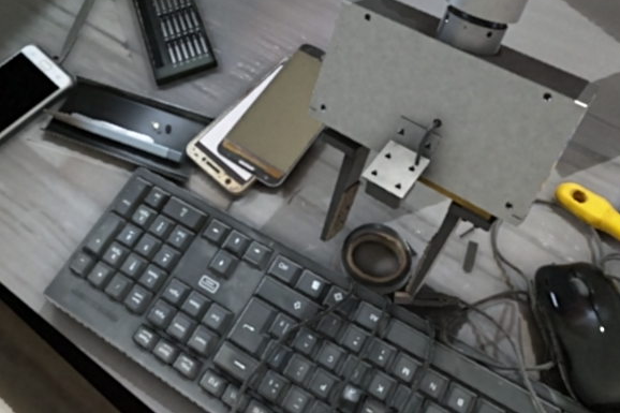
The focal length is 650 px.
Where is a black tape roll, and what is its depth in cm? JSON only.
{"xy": [399, 245], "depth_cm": 48.5}
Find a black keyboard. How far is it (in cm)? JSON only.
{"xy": [311, 341], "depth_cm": 44.9}
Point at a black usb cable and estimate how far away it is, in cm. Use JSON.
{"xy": [432, 297], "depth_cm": 46.2}
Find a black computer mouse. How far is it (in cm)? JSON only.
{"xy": [570, 295], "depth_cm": 43.3}
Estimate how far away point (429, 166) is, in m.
0.396
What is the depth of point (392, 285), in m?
0.471
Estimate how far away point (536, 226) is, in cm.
49.2
